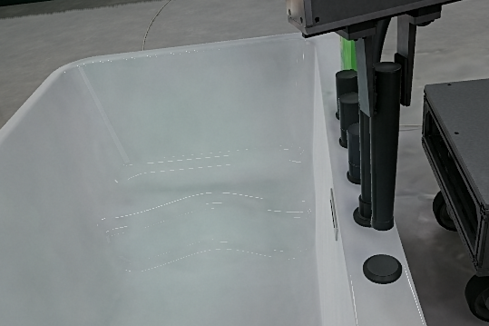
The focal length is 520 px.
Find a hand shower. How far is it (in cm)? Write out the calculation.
Position in the image: (391, 87)
Edges: (370, 145), (398, 146)
Size in the image = √((398 - 370)² + (146 - 145)²) = 28 px
Physical size ≈ 2.7 cm
Depth = focal length · physical size / size in the image = 520 · 2.7 / 28 = 50.1 cm
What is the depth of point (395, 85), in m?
0.475
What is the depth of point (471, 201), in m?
1.179
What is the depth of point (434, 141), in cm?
135.0
